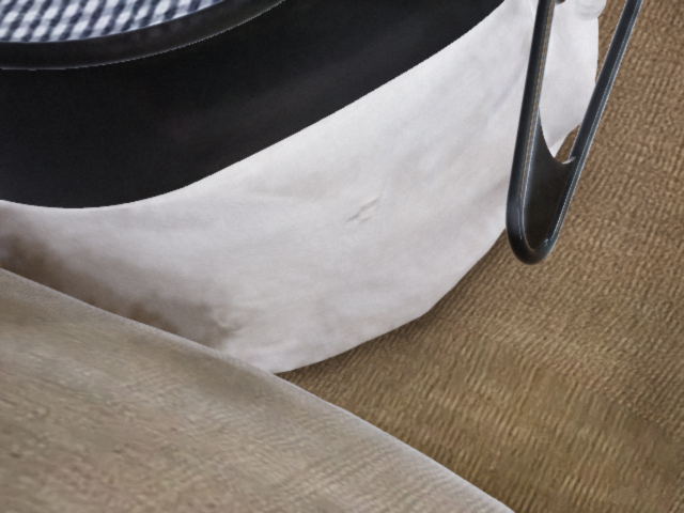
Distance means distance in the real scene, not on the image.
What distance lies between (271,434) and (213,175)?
0.348 ft

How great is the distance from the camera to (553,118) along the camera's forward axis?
0.794 meters

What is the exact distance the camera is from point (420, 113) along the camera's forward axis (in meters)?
0.647

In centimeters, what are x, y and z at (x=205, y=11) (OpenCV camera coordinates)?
(-4.2, -7.5, 52.0)

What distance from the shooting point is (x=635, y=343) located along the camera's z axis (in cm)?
90.8

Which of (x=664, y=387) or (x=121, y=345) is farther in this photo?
(x=664, y=387)

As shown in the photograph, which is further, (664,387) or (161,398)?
(664,387)

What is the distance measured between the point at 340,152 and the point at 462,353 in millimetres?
317

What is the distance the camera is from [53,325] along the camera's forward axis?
686 millimetres

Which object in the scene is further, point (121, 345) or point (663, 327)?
point (663, 327)

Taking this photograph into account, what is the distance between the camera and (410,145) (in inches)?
26.38

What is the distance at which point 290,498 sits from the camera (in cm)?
59.2

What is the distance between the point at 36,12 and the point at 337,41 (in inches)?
3.94

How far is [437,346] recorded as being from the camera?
938 millimetres

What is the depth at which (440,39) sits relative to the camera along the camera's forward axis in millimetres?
606

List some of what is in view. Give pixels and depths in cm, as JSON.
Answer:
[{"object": "black hanger", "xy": [543, 199], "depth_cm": 63.6}]

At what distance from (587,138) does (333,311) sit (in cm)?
24.3

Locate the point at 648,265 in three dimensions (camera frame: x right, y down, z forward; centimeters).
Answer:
(16.6, 0.5, 92.1)
